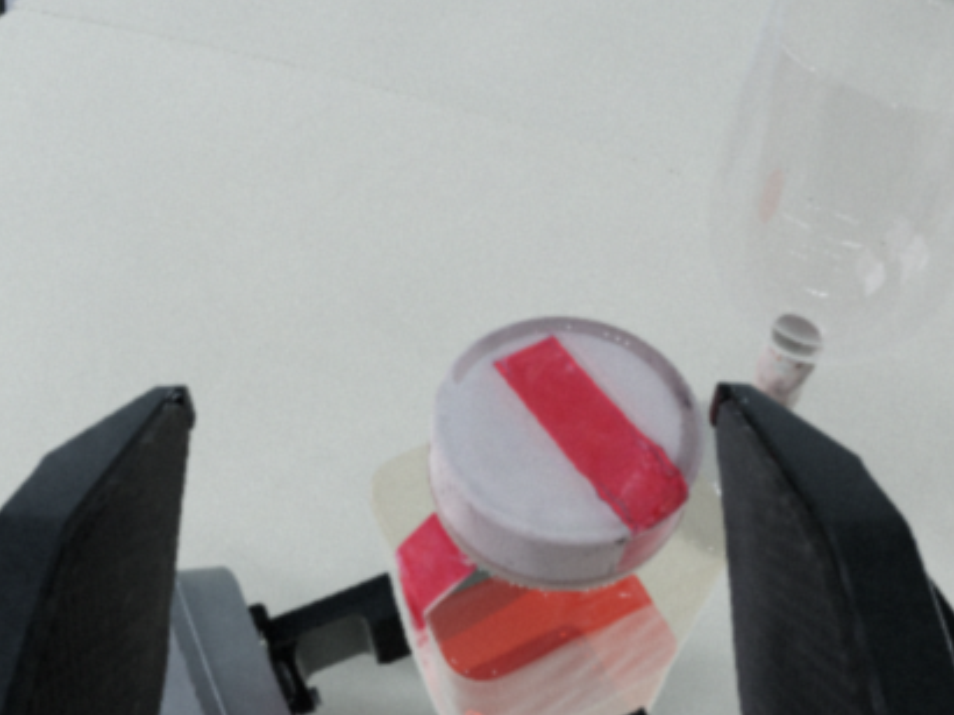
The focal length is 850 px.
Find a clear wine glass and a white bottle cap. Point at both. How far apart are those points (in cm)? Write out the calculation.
Clear wine glass: at (813, 238), depth ≈ 16.6 cm
White bottle cap: at (524, 455), depth ≈ 11.2 cm
Offset in the image plane ≈ 7.3 cm
Depth offset = 16.6 - 11.2 = 5.4 cm
Total distance = √(offset in the image plane² + depth offset²) = √(7.3² + 5.4²) = 9.1 cm
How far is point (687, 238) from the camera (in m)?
0.370
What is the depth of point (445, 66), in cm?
46.9
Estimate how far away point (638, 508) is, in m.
0.106
